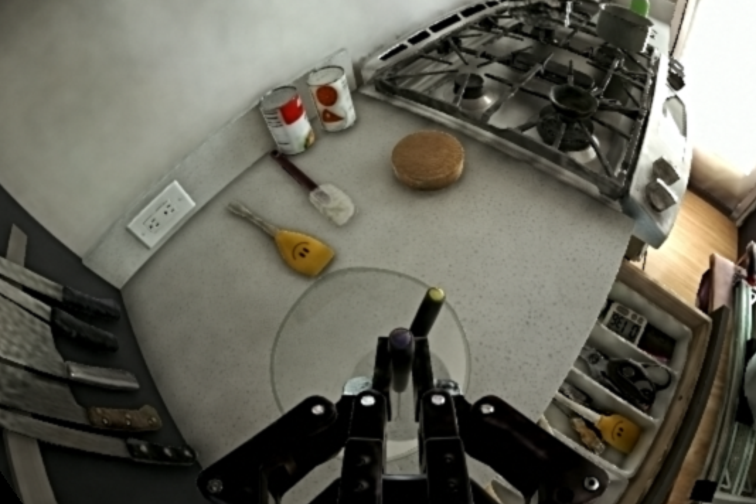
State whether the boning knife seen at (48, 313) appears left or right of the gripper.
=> To center on the boning knife seen at (48, 313), the arm must translate left.
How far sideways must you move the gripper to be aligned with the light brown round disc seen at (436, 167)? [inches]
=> The left/right displacement of the light brown round disc seen at (436, 167) relative to the tool tip is 2.3 inches right.
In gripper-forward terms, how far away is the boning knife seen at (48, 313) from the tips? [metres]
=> Moving straight along its axis, the tool tip reaches the level of the boning knife seen at (48, 313) after 0.038 metres.
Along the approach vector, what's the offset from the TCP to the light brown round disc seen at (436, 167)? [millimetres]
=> Projected onto the approach axis, the distance from the fingertips to the light brown round disc seen at (436, 167) comes to 349 millimetres.
